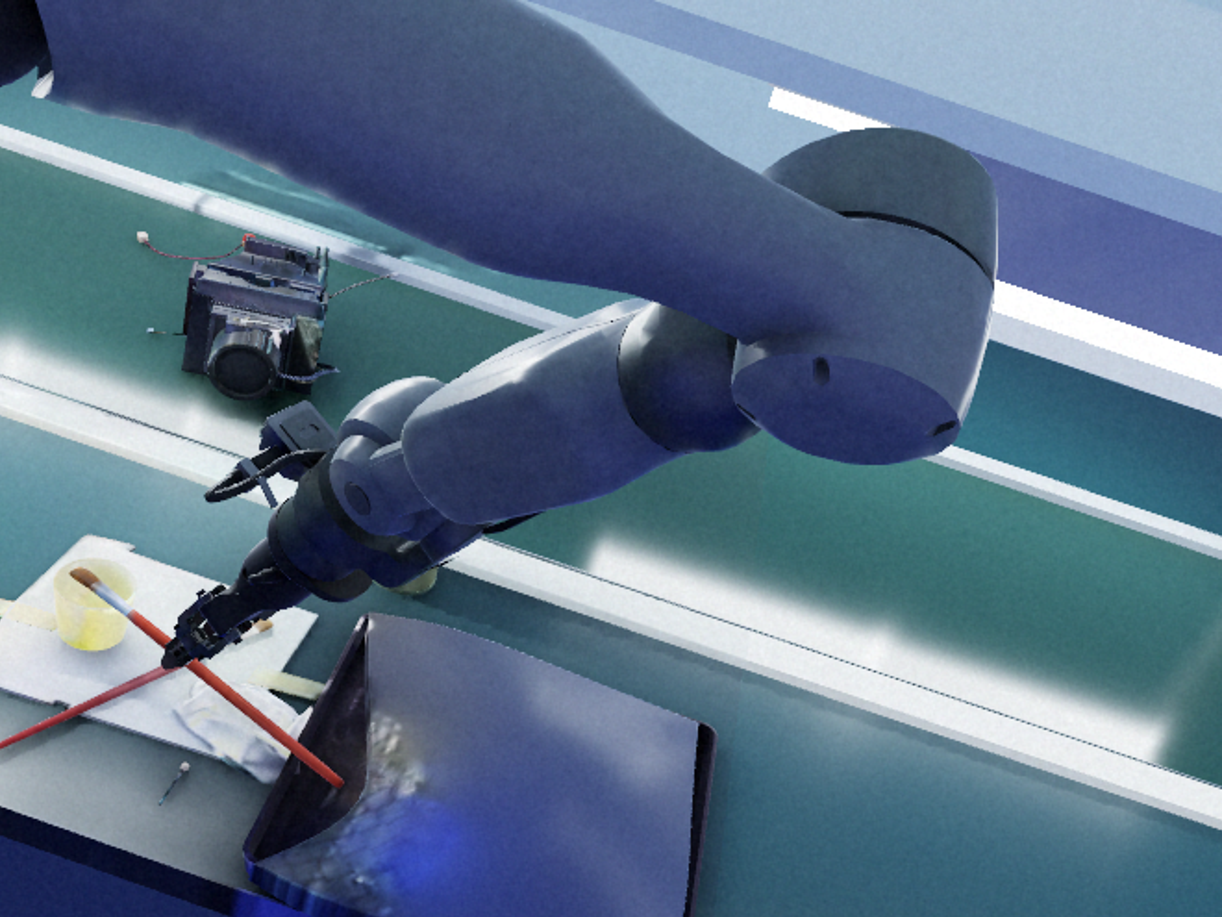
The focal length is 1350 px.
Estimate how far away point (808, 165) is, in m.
0.514
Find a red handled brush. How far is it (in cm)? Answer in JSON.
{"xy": [232, 697], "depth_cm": 100.0}
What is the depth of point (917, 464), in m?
1.686
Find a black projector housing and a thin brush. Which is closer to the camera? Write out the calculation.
Black projector housing: at (243, 356), depth ≈ 130.6 cm
Thin brush: at (119, 691), depth ≈ 101.8 cm
Depths: 101.8 < 130.6
Closer: thin brush
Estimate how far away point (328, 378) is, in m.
1.471
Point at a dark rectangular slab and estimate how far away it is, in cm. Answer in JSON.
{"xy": [493, 790], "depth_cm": 99.1}
